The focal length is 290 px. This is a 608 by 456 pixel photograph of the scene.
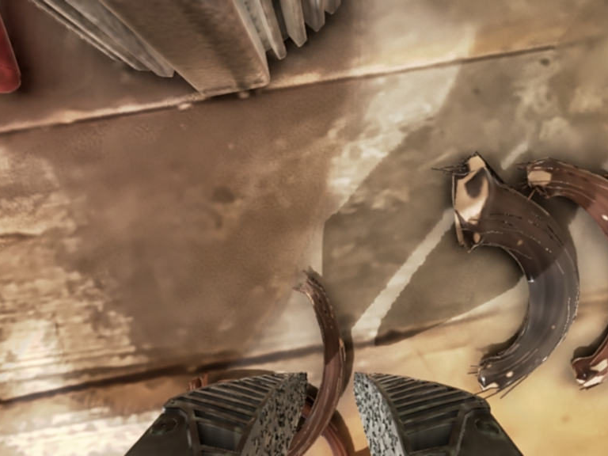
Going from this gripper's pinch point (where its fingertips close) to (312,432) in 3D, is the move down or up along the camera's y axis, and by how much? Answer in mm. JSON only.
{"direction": "down", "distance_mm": 26}

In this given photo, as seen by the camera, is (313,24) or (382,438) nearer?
(382,438)

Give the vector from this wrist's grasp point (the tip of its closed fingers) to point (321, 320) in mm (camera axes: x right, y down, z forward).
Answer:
(-4, -18, 7)

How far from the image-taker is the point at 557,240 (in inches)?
4.25

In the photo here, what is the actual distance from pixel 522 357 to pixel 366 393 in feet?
0.239

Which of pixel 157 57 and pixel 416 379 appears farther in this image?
pixel 157 57

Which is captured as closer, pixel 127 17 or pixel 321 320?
pixel 127 17

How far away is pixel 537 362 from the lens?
0.112 meters

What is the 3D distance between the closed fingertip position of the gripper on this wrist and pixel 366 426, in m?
0.025

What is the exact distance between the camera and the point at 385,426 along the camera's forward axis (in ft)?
0.229

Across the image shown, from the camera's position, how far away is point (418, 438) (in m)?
0.061

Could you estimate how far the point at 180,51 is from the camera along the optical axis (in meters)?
0.098

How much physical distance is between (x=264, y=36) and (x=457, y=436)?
143mm

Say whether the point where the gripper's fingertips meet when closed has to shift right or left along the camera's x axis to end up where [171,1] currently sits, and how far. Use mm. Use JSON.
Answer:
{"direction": "left", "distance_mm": 44}

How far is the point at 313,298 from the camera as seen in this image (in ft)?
0.408

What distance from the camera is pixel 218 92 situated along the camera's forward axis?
12.7 cm

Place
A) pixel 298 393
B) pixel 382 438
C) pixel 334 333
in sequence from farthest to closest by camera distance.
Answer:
1. pixel 334 333
2. pixel 298 393
3. pixel 382 438

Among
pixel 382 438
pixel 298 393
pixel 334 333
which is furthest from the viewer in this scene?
pixel 334 333

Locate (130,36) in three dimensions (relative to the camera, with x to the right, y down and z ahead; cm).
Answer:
(-5.7, -6.4, 10.6)

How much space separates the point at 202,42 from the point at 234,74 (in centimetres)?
2.1

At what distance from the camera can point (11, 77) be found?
135mm

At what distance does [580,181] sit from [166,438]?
161 mm

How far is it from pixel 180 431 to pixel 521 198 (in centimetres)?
13.6

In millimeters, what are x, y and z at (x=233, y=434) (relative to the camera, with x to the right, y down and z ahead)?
(-14, 44, 65)

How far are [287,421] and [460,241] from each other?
93 mm

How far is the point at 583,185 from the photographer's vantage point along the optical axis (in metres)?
0.106

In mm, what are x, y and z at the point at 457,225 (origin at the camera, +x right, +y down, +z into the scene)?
(65, -1, 116)
